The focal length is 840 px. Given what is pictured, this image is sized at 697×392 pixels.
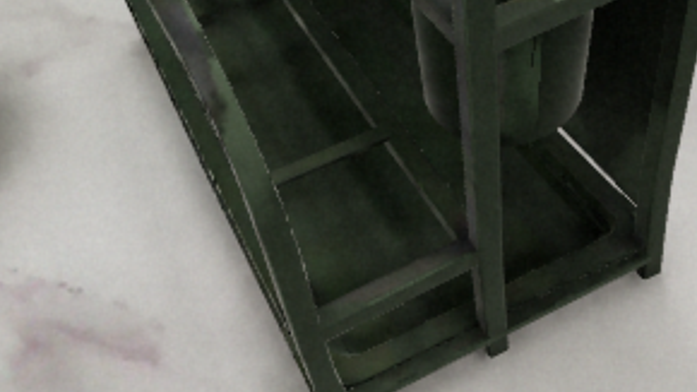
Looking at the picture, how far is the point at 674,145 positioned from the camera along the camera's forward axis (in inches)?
13.65

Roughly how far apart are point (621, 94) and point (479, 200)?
0.313 ft

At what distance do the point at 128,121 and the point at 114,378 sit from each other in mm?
185

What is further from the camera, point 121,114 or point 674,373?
point 121,114

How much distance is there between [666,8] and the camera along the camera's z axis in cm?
30.1

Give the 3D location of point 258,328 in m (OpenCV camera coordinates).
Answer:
(-0.046, 0.067, 0.437)

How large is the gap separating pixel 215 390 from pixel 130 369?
0.047m

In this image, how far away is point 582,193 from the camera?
0.432 metres

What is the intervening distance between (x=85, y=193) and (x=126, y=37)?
0.477 feet

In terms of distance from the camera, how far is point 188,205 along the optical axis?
1.631 feet

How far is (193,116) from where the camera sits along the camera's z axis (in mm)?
418

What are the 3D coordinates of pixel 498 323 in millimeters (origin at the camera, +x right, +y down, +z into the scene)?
(68, 58, 383)

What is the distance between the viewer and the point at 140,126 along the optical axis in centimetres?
54.7

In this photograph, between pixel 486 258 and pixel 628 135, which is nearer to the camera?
pixel 486 258

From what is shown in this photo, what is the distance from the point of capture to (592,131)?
39.8 cm

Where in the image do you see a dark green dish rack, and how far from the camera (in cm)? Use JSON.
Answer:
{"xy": [445, 270], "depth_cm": 33.7}

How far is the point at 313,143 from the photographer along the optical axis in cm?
49.9

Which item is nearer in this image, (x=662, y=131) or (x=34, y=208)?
(x=662, y=131)
